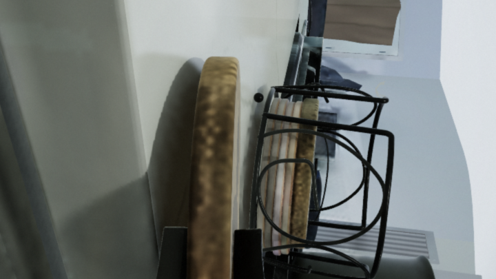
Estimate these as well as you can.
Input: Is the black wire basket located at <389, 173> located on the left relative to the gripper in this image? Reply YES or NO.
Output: NO
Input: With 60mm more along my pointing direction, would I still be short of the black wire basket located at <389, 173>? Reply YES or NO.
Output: YES
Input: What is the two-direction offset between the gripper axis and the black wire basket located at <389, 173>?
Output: right 89mm, down 54mm
